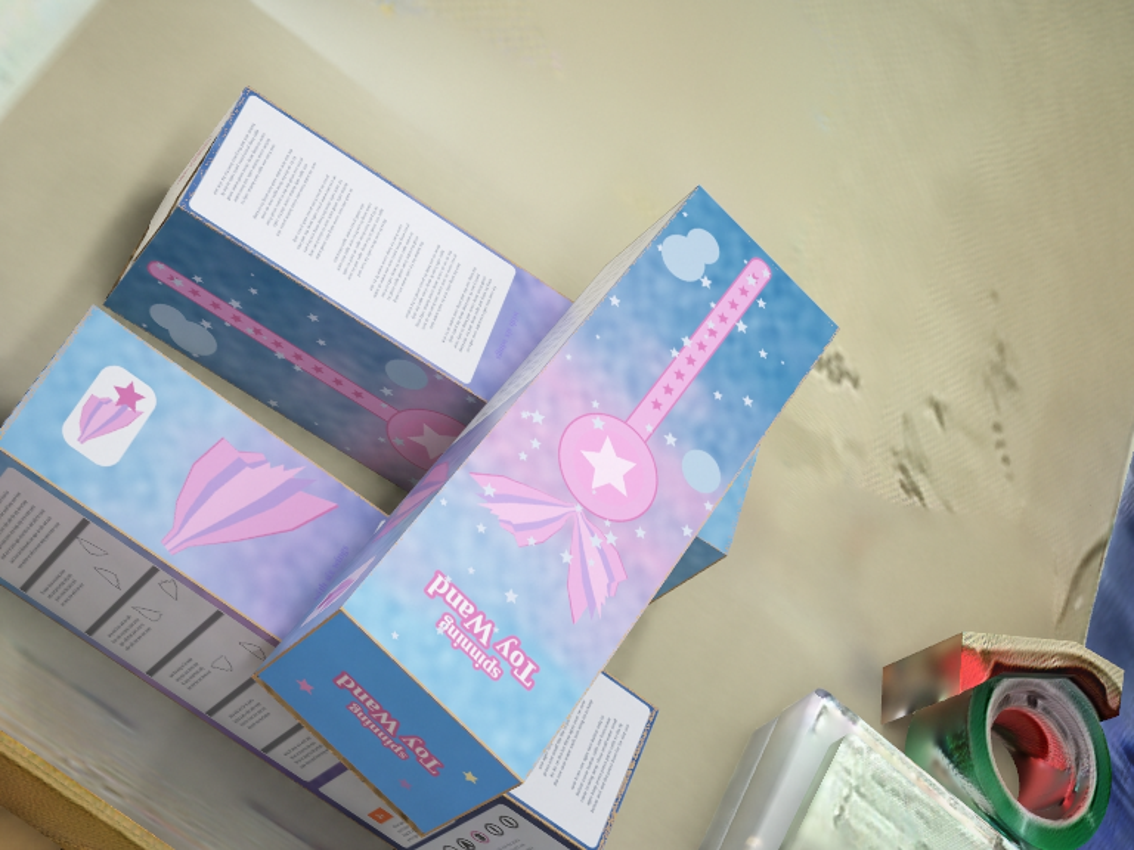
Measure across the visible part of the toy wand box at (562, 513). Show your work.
Real size ≈ 11.7 cm
Edge pixels: (465, 429), (655, 593)
Size in the image = √((655 - 465)² + (593 - 429)²) = 251 px
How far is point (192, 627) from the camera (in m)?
0.874
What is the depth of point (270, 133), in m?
0.968
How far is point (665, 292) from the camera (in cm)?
94.4
